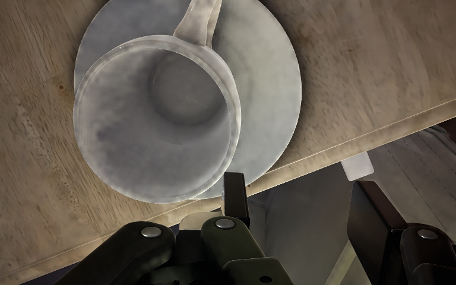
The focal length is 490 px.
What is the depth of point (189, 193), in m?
0.28
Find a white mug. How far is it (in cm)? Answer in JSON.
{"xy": [157, 148], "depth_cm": 34.4}
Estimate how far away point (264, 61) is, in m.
0.36
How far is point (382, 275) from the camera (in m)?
0.14
